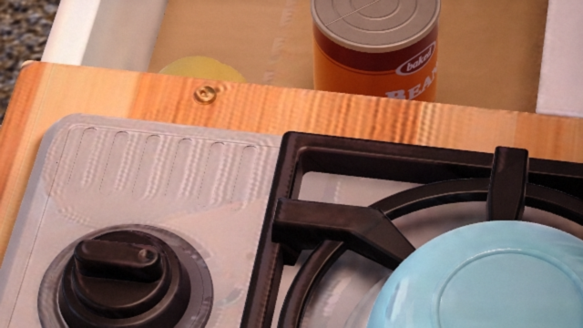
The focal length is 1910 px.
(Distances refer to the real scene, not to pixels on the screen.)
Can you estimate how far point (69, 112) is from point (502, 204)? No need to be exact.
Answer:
15 cm
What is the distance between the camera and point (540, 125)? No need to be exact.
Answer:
58 cm
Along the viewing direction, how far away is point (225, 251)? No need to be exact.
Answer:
54 cm
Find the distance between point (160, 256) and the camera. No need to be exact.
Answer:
51 cm
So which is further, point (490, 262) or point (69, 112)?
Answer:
point (69, 112)
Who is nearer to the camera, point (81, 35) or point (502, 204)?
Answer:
point (502, 204)
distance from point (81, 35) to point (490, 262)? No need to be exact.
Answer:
20 cm
